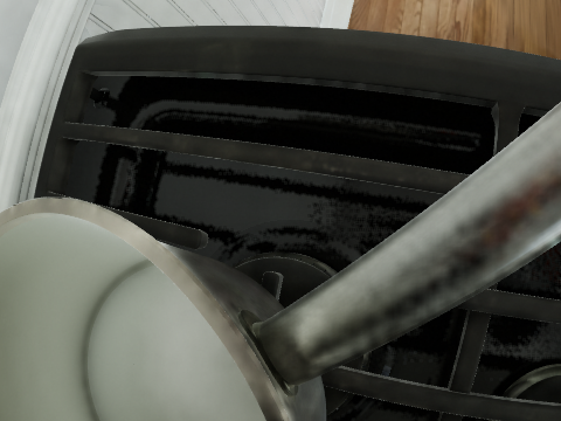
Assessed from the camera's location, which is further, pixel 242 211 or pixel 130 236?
pixel 242 211

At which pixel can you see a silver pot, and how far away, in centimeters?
[138, 395], 21.0 centimeters

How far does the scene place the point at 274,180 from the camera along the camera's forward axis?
0.887 feet

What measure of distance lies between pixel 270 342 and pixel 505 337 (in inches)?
6.88

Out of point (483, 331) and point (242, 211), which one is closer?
point (483, 331)

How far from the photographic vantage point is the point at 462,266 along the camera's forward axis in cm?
8.3

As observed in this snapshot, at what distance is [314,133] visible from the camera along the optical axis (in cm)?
24.7

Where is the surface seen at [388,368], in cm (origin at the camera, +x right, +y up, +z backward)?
(6.6, -9.9, -23.2)

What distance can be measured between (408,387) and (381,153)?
13.8cm

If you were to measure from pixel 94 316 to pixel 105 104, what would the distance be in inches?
6.66

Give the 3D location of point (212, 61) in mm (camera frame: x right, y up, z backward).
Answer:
(-40, 87, -223)

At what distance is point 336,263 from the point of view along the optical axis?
24.8 cm

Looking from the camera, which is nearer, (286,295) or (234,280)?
(234,280)

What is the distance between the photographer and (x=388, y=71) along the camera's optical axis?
19.0 centimetres

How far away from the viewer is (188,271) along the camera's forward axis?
0.10m

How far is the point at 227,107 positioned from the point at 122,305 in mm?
143

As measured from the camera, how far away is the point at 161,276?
21.3 centimetres

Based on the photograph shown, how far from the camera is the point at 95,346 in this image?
8.81 inches
